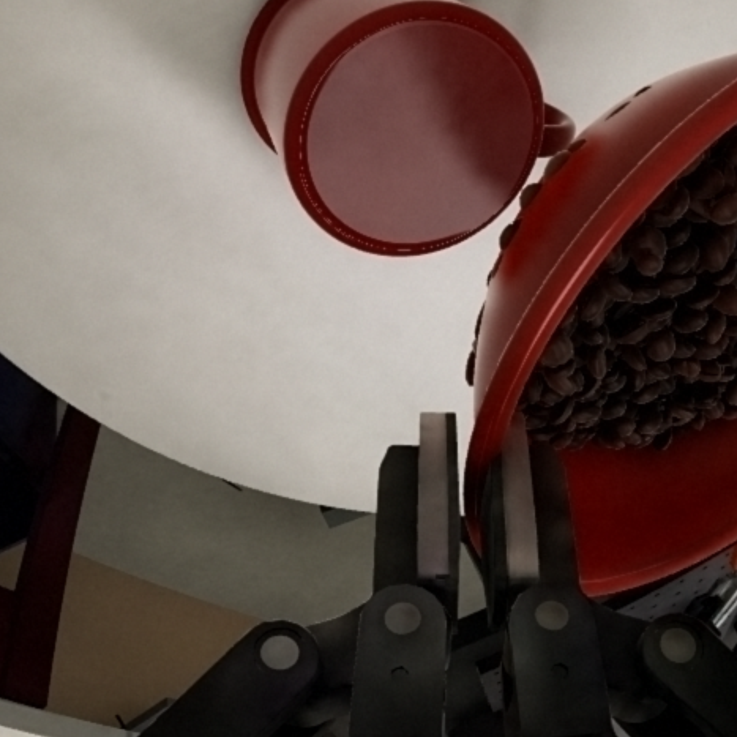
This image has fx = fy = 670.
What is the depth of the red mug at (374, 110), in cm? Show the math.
Actual size ≈ 7.3 cm
Opposite edges: (285, 173), (501, 24)
Apparent size = √((501 - 285)² + (173 - 24)²) = 262 px
Distance from the camera = focal length · actual size / apparent size = 670 · 7.3 / 262 = 18.7 cm
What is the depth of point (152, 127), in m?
0.234
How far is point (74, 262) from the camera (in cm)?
25.0
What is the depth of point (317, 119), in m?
0.174
